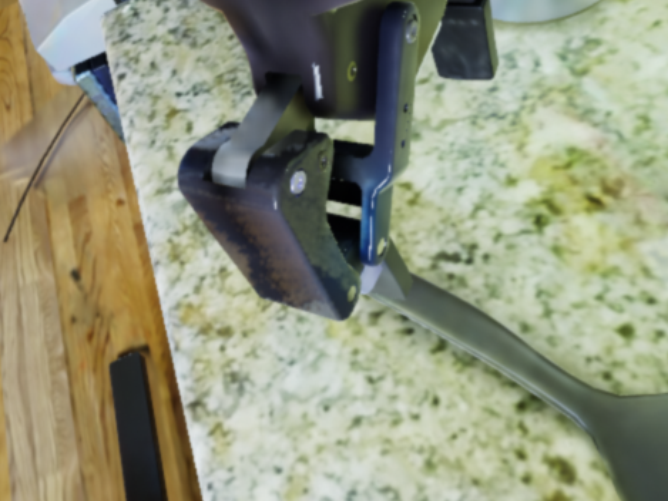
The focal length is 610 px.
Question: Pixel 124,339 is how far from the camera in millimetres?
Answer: approximately 1393 millimetres

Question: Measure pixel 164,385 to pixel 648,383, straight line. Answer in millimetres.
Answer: approximately 1163 millimetres

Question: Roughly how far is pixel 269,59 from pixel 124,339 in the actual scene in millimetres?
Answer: approximately 1374 millimetres

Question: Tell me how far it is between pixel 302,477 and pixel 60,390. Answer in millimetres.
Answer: approximately 1226 millimetres

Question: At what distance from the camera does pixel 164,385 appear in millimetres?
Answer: approximately 1328 millimetres

